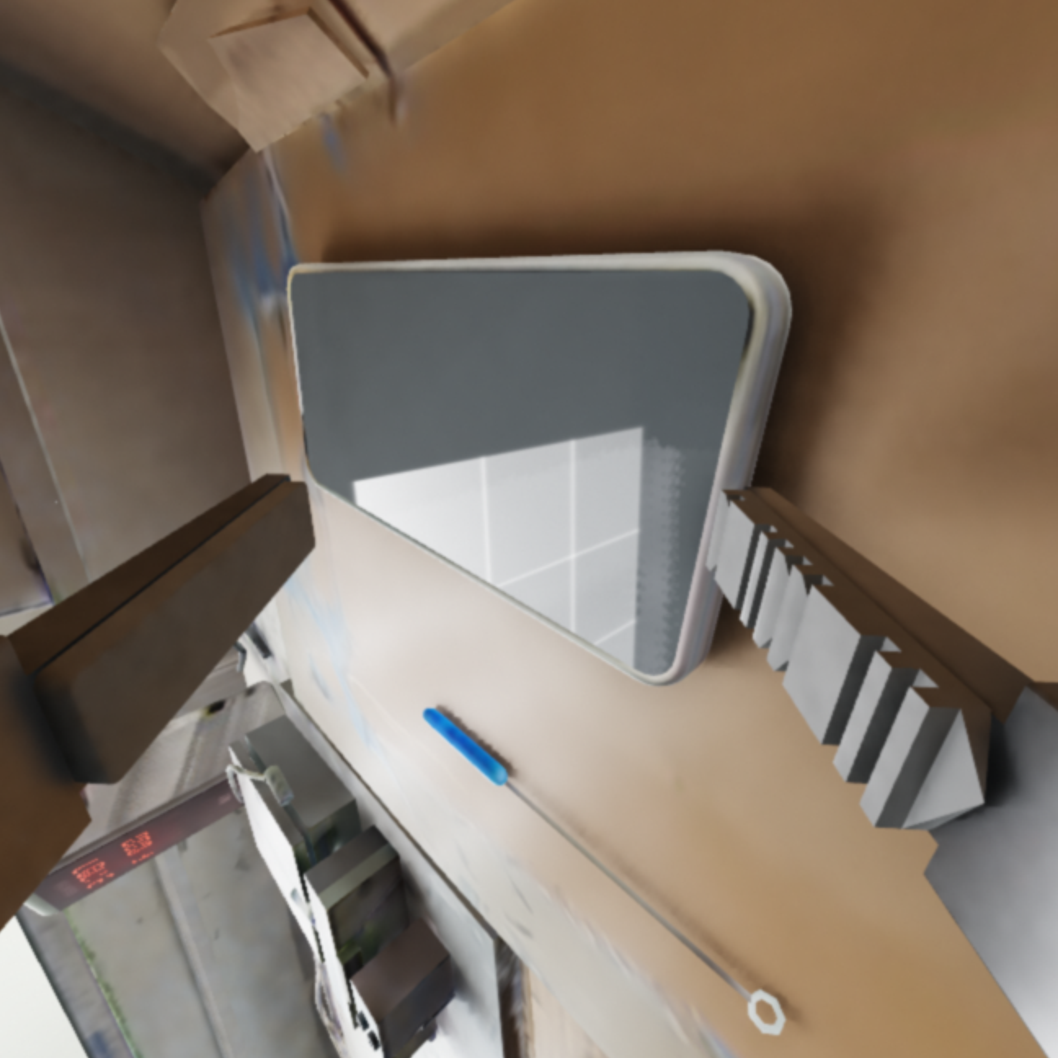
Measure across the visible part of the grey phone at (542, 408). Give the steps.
True size ≈ 7.8 cm
Endpoints: (538, 256), (549, 626)
Size in pixels = √((549 - 538)² + (626 - 256)²) = 370 px
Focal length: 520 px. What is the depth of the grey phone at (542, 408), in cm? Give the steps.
Depth = focal length · true size / size in pixels = 520 · 7.8 / 370 = 11.0 cm
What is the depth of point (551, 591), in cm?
12.0
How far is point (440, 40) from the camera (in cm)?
11.7
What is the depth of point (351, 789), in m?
0.309
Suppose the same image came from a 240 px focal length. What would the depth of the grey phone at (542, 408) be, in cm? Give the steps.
Depth = focal length · true size / size in pixels = 240 · 7.8 / 370 = 5.1 cm
